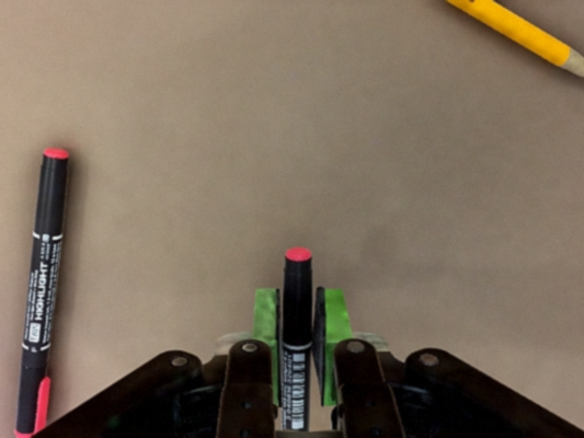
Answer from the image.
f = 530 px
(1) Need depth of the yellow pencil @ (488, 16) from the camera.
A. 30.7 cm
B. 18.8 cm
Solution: B
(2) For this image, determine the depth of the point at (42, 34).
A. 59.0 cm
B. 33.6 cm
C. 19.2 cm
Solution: C
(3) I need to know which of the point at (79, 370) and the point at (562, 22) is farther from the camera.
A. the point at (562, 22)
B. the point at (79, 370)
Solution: B
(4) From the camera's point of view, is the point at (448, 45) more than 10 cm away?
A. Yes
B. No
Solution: A
